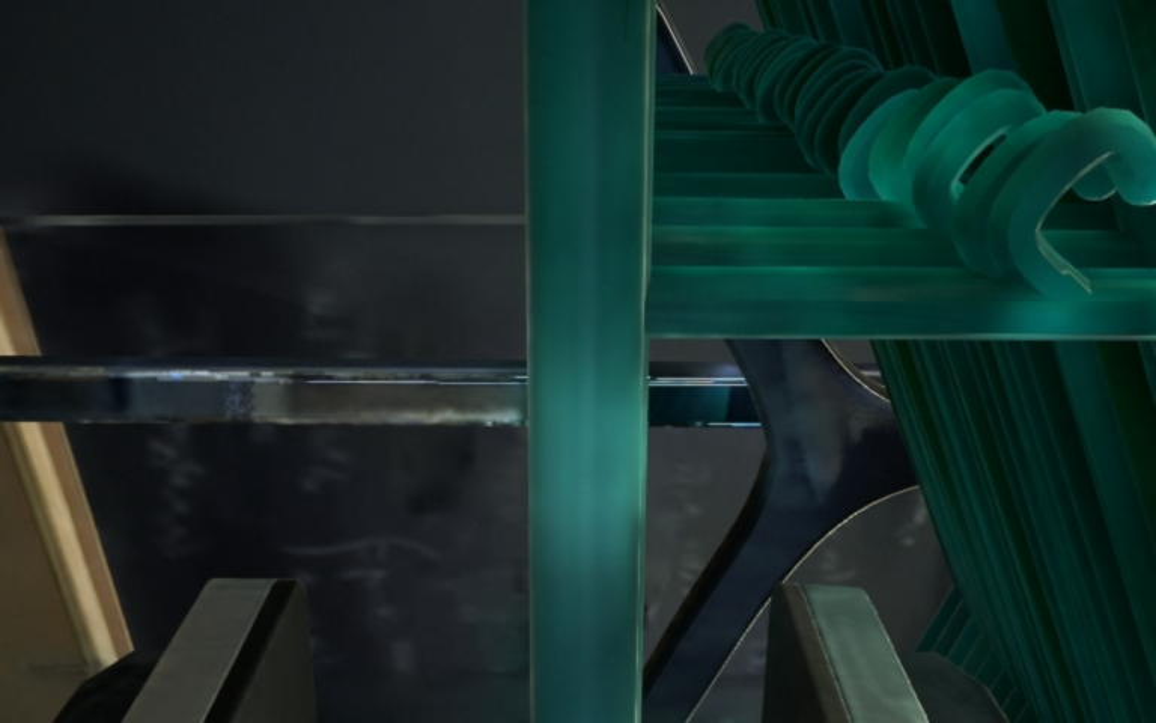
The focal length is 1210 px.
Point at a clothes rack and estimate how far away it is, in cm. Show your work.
Position in the image: (79, 392)
Edges: (263, 424), (264, 358)
Size in the image = √((264 − 263)² + (424 − 358)²) = 66 px
Physical size ≈ 3.0 cm
Depth = focal length × physical size / size in the image = 1210 × 3.0 / 66 = 55.0 cm
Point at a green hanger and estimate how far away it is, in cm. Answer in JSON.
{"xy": [611, 181], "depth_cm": 8.7}
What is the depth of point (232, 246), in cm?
147.8
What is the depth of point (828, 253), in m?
0.113
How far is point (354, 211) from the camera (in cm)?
145.1
